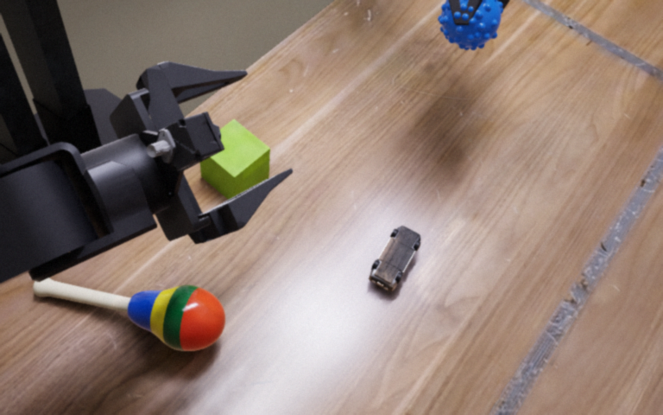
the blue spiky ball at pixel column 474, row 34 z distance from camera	65.2 cm.
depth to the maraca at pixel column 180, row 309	60.8 cm.
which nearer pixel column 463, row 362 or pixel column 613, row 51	Pixel column 463, row 362.
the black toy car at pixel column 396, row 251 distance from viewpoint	70.3 cm.
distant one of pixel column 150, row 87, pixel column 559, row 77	Pixel column 559, row 77.
